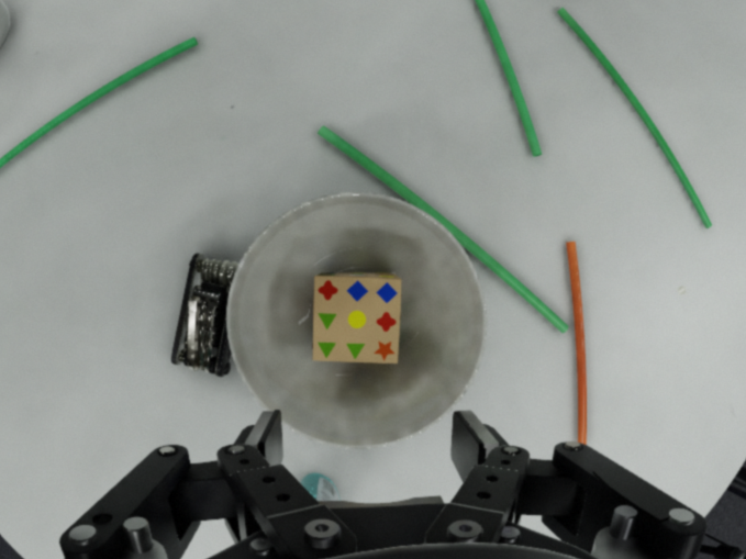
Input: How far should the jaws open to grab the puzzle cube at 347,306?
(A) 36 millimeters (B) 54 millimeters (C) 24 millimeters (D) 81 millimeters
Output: (B) 54 millimeters
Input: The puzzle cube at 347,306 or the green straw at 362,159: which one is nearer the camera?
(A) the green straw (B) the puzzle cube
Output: (B) the puzzle cube
